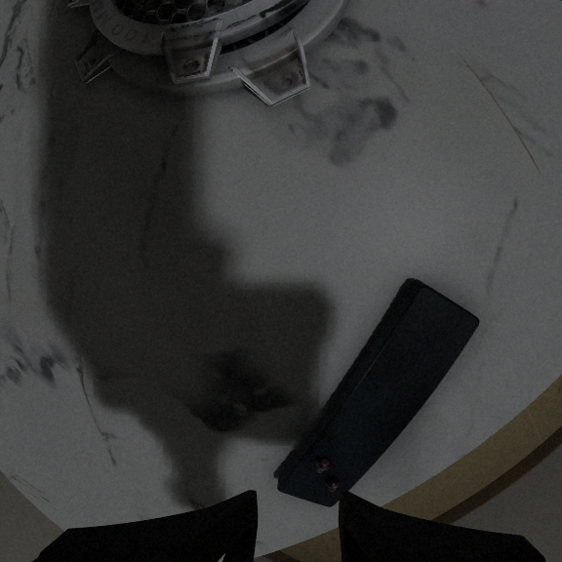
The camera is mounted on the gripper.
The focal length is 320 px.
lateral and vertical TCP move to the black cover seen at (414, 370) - Right: 5 cm; up: 5 cm
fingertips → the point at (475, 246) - 12 cm
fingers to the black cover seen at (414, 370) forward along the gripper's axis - 2 cm
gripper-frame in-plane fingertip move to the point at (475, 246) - Right: 7 cm; up: 9 cm
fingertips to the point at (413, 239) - Right: 4 cm; up: 10 cm; forward: 2 cm
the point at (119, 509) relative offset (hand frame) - Left: 13 cm; down: 7 cm; forward: 7 cm
